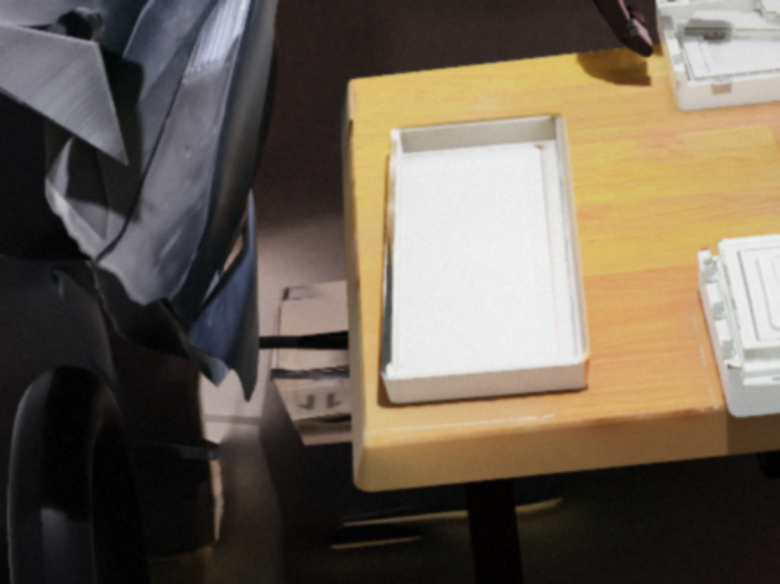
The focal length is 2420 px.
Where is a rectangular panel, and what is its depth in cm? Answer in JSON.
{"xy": [755, 392], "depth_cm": 213.4}
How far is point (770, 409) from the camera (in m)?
2.143
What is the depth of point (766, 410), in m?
2.144
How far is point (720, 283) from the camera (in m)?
2.284
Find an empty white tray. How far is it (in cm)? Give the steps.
Position in the image: (511, 192)
Endpoints: (385, 265), (579, 249)
Size in the image = √((579 − 385)² + (265 − 249)²) = 195 px
Actual size ≈ 19.0 cm
Depth = focal length × actual size / size in the image = 2420 × 19.0 / 195 = 235.8 cm
